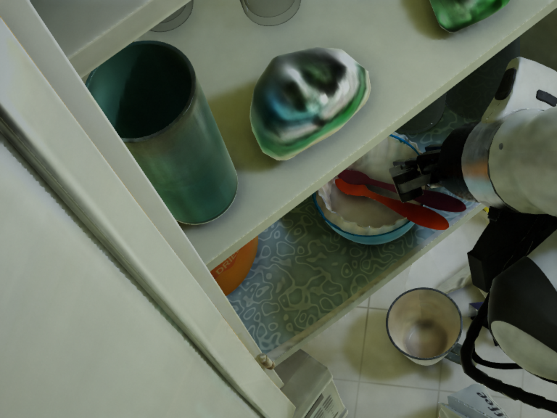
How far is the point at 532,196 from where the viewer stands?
0.741 metres

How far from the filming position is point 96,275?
498 millimetres

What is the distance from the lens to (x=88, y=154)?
443 millimetres

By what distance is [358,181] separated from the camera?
1.022 meters

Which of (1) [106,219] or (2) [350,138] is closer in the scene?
(1) [106,219]

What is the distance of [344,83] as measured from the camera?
71.1cm

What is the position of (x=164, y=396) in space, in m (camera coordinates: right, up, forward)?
(-0.076, -0.125, 0.639)

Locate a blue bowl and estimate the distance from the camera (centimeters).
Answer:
(384, 236), 97.8 centimeters

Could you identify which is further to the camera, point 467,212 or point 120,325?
point 467,212

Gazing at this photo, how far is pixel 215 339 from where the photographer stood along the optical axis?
68.9cm

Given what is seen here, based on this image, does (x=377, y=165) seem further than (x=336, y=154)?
Yes

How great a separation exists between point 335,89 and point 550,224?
0.886ft

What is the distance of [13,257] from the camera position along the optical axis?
41.7 centimetres

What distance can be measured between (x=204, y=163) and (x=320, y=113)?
10.0cm

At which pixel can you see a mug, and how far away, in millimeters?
[419,321], 1340 millimeters

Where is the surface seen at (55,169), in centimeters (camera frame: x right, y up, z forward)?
(-9.7, 1.7, 41.8)

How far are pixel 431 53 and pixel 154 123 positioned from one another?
0.229m

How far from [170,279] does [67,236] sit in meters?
0.128

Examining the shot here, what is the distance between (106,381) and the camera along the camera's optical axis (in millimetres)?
544

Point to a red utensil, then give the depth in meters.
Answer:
(436, 221), 0.953 meters

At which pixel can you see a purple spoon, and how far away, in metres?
[437, 197], 0.967 metres
